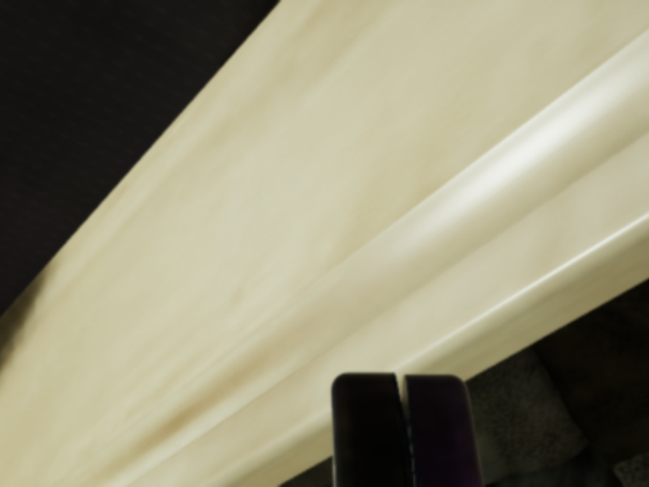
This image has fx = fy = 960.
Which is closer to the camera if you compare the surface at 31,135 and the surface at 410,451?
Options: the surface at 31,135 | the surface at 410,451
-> the surface at 410,451
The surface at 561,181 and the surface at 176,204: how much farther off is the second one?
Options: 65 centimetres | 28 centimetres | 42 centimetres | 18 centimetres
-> 18 centimetres
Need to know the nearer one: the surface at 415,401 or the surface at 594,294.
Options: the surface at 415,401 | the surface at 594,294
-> the surface at 415,401
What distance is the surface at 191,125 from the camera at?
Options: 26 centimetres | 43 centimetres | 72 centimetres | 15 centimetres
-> 43 centimetres
